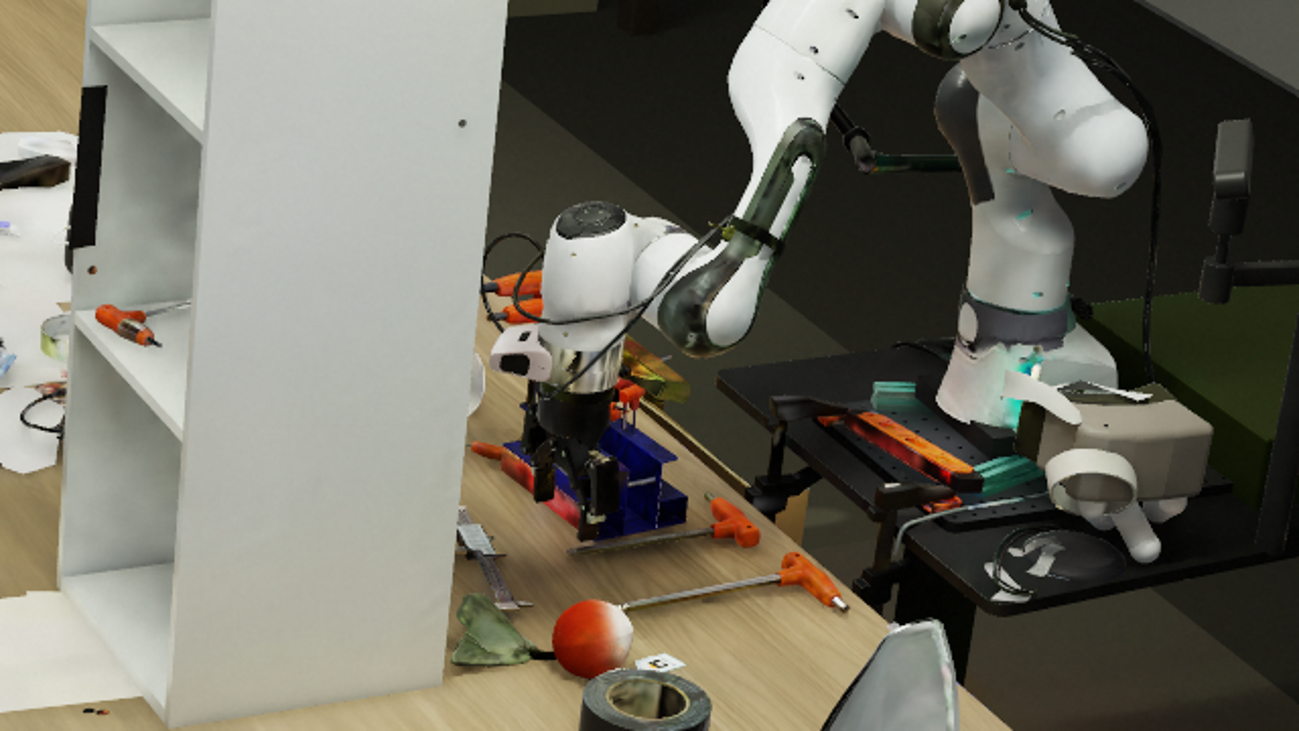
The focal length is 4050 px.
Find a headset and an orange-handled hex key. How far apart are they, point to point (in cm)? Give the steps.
Headset: at (1052, 425), depth ~ 428.4 cm
Orange-handled hex key: at (806, 577), depth ~ 433.4 cm
Offset across the image ~ 30.5 cm
Depth offset = 433.4 - 428.4 = 5.0 cm
Total distance = sqrt(offset across the image**2 + depth offset**2) = sqrt(30.5**2 + 5.0**2) = 30.9 cm
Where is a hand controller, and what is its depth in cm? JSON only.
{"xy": [1090, 457], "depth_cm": 421.9}
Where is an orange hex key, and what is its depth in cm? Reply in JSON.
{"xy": [733, 516], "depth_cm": 444.2}
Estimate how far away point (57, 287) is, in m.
4.87
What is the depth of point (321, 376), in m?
3.85
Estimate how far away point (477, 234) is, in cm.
386.6
